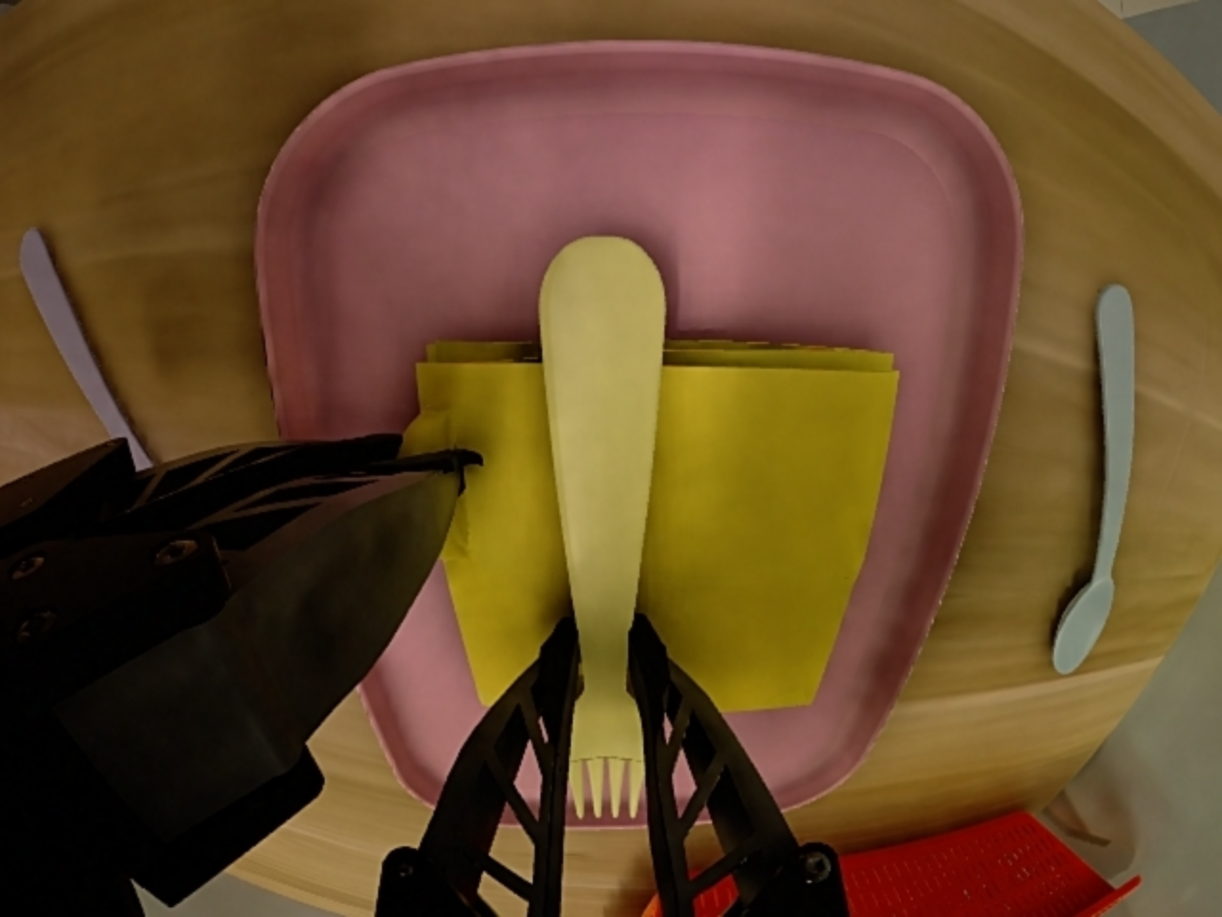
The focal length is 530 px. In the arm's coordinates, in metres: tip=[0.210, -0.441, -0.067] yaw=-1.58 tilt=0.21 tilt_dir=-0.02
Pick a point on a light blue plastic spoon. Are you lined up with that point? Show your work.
Light blue plastic spoon: at (1121, 398)
Going straight down, the gripper lands at: (604, 630)
Offset right in the picture ~ 0.162 m
Offset up in the picture ~ 0.061 m
Picture right, in the arm's axes = (cos(yaw), sin(yaw)) = (cos(-1.58), sin(-1.58)) = (-0.009, -1.000)
Picture up, in the arm's axes = (-sin(yaw), cos(yaw)) = (1.000, -0.009)
Move = offset right * picture right + offset up * picture up = 0.162 * (-0.009, -1.000) + 0.061 * (1.000, -0.009) = (0.060, -0.163) m
New position = tip + move = (0.210, -0.441) + (0.060, -0.163) = (0.270, -0.604) m
Length of the move = sqrt(0.060**2 + (-0.163)**2) = 0.174 m
Lined up (within 0.02 m)? 0.174 >= 0.02, so no
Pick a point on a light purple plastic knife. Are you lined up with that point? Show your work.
Light purple plastic knife: at (50, 283)
Going straight down, the gripper lands at: (604, 630)
Offset right in the picture ~ -0.185 m
Offset up in the picture ~ 0.101 m
Picture right, in the arm's axes = (cos(yaw), sin(yaw)) = (cos(-1.58), sin(-1.58)) = (-0.009, -1.000)
Picture up, in the arm's axes = (-sin(yaw), cos(yaw)) = (1.000, -0.009)
Move = offset right * picture right + offset up * picture up = -0.185 * (-0.009, -1.000) + 0.101 * (1.000, -0.009) = (0.103, 0.184) m
New position = tip + move = (0.210, -0.441) + (0.103, 0.184) = (0.313, -0.257) m
Length of the move = sqrt(0.103**2 + 0.184**2) = 0.211 m
Lined up (within 0.02 m)? 0.211 >= 0.02, so no
